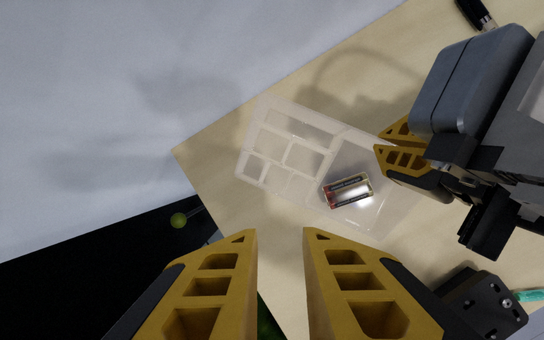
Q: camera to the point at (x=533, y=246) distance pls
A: Relative to the camera, the point at (x=533, y=246) sits at a depth of 259 millimeters.
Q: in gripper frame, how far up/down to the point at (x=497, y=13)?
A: For the arm to point straight at the point at (x=497, y=13), its up/down shift in the gripper's frame is 110 millimeters up.
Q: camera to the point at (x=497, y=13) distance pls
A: Relative to the camera, the point at (x=497, y=13) sits at a depth of 255 millimeters.
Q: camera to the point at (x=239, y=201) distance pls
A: Relative to the camera, the point at (x=239, y=201) sits at a depth of 265 millimeters.
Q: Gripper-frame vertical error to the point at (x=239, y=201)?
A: The TCP, moving up or down in the gripper frame to center on the point at (x=239, y=201), needs to go 93 millimeters down.
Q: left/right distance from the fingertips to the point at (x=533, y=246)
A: The TCP must translate sideways to align with the point at (x=533, y=246), by 316 millimeters right.
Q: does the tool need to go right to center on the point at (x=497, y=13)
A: Yes
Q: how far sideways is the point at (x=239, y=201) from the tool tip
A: The arm's lateral step to align the jaws with the point at (x=239, y=201) is 44 millimeters left.
